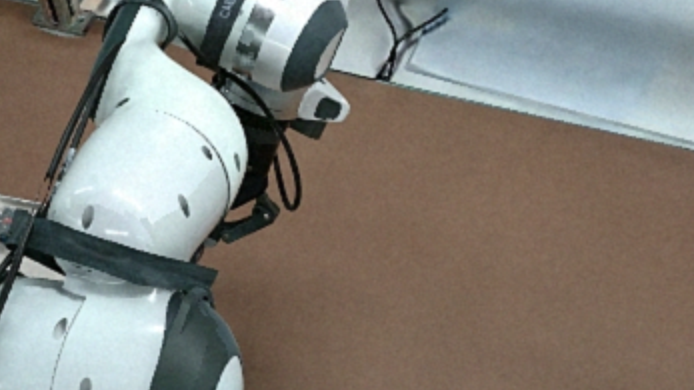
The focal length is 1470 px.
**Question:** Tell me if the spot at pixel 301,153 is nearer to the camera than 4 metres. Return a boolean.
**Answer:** true

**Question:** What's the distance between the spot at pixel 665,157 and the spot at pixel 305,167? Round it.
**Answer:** 0.4 metres

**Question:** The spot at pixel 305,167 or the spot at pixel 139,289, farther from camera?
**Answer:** the spot at pixel 305,167

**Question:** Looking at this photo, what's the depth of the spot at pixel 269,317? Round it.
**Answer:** 1.7 metres

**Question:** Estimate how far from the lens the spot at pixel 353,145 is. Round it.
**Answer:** 1.9 metres

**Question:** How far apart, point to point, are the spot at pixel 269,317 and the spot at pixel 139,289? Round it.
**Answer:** 0.8 metres

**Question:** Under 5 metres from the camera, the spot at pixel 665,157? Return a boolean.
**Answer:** true

